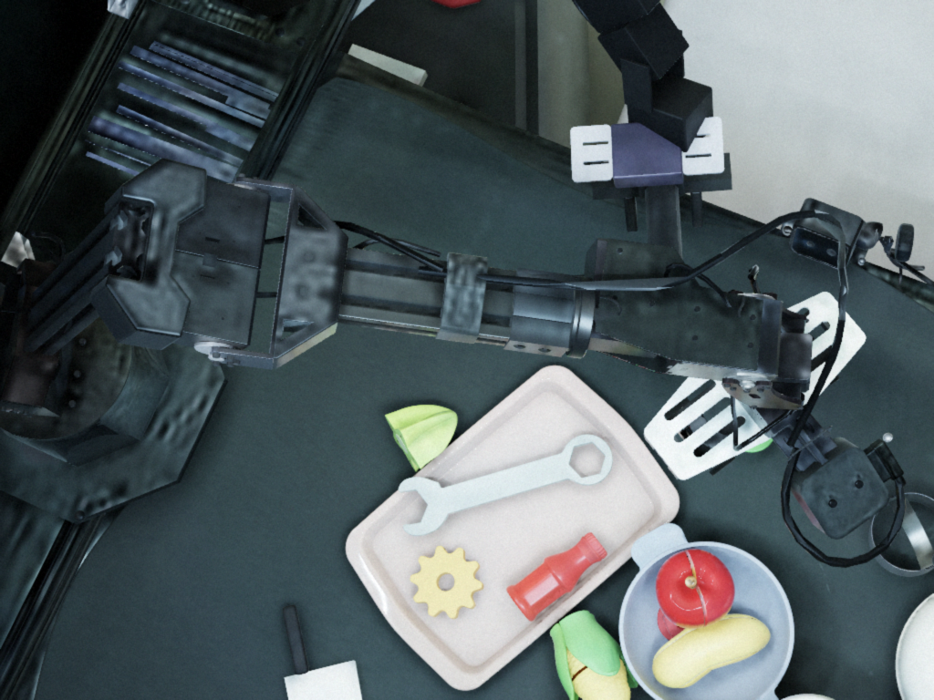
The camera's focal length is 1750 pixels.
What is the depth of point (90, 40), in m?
1.430
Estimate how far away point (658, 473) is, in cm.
127.6
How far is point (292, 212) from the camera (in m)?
0.974
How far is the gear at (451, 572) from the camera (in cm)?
125.3
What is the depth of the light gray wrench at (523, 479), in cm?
128.3
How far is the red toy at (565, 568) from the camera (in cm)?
126.2
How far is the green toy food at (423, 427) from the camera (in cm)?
130.6
